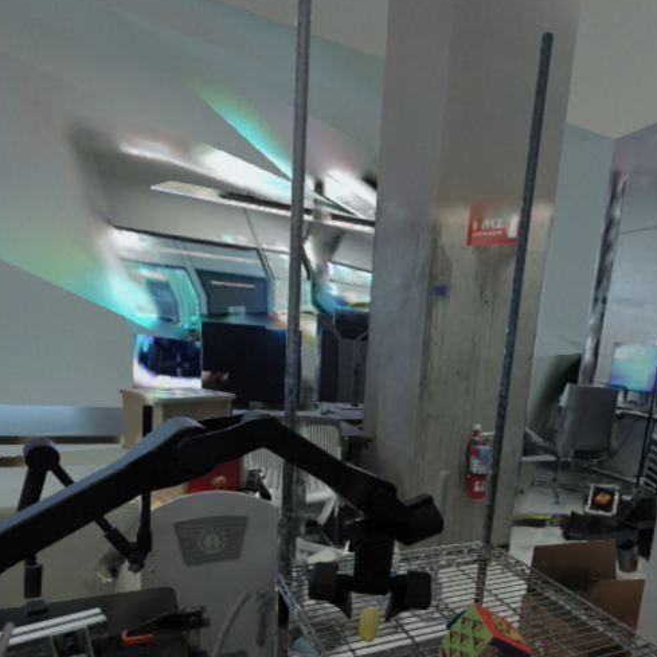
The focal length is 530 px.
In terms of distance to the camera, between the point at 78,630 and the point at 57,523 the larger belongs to the point at 78,630.
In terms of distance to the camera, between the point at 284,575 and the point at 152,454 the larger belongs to the point at 284,575.
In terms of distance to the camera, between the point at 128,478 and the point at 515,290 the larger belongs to the point at 515,290.
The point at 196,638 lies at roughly 70.1 cm from the camera.
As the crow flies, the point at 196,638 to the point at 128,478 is 30.8 cm.
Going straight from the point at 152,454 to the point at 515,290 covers 87.5 cm.
